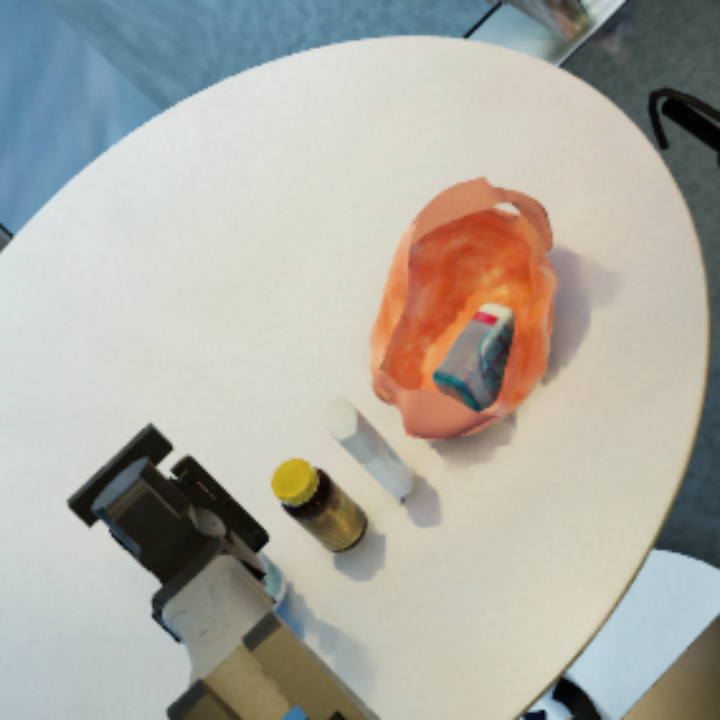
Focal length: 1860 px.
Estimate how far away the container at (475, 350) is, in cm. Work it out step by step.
Real size ≈ 5.3 cm
Edges: (456, 338), (504, 369)
Size in pixels = √((504 - 456)² + (369 - 338)²) = 57 px
Depth = focal length · real size / size in pixels = 1860 · 5.3 / 57 = 172.9 cm
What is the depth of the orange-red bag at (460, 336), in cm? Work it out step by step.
Real size ≈ 24.6 cm
Edges: (448, 438), (479, 177)
Size in pixels = √((479 - 448)² + (438 - 177)²) = 263 px
Depth = focal length · real size / size in pixels = 1860 · 24.6 / 263 = 174.0 cm
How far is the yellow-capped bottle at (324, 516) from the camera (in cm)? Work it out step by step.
Real size ≈ 4.7 cm
Edges: (309, 532), (347, 494)
Size in pixels = √((347 - 309)² + (532 - 494)²) = 54 px
Depth = focal length · real size / size in pixels = 1860 · 4.7 / 54 = 161.9 cm
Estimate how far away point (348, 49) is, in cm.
207.9
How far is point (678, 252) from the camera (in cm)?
175.5
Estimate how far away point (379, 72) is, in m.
2.040
